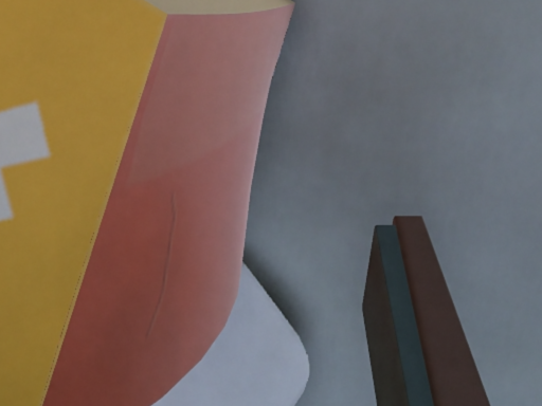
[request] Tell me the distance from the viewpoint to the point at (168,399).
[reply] Maybe 7 inches.
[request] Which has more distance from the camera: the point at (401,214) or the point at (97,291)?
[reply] I'd go with the point at (401,214).
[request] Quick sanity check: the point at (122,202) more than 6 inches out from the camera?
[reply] No.
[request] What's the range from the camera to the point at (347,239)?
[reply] The camera is 7 inches from the point at (347,239).
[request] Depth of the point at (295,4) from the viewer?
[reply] Close to 6 inches.
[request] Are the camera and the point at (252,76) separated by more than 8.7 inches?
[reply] No.
